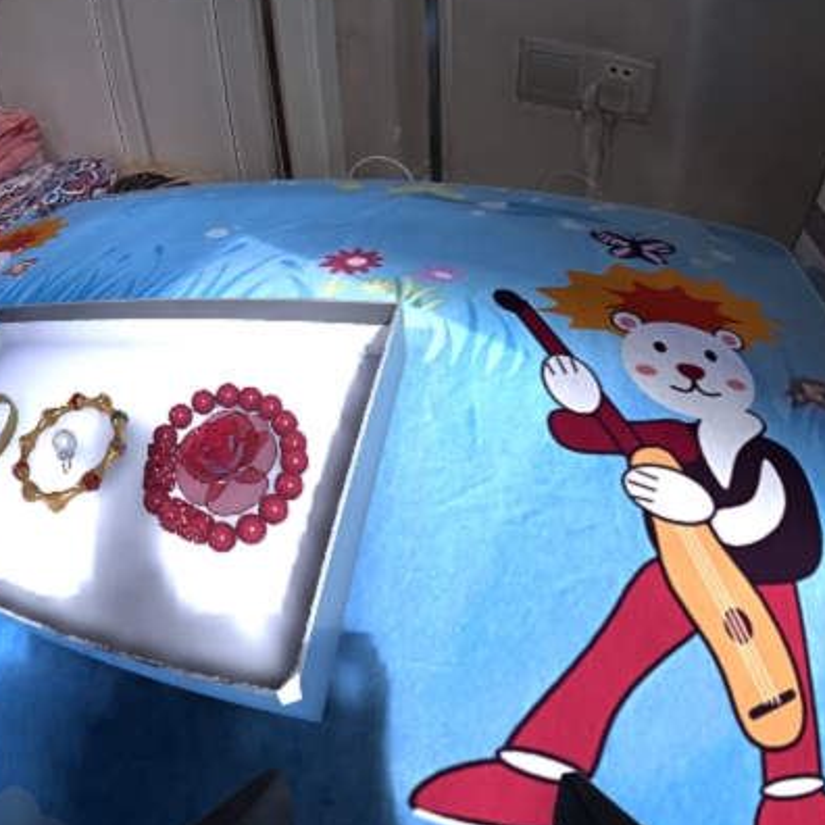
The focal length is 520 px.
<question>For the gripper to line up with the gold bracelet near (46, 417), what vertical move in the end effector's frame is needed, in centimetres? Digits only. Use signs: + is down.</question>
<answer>-4.8</answer>
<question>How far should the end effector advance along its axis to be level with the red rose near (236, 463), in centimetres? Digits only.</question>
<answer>13.7</answer>
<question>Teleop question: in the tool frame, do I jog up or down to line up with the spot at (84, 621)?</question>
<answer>down</answer>
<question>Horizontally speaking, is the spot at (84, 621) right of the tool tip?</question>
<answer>no</answer>
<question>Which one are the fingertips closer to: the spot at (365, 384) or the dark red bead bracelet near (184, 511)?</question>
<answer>dark red bead bracelet near (184, 511)</answer>
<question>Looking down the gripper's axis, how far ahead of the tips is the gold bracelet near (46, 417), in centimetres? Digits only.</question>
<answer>15.9</answer>
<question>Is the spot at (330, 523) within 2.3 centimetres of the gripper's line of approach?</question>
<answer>no</answer>
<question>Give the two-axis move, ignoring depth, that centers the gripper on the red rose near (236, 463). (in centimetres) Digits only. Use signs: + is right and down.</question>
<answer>[-8.1, -3.0]</answer>
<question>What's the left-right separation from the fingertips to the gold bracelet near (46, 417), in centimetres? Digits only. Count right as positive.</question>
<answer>-20.5</answer>
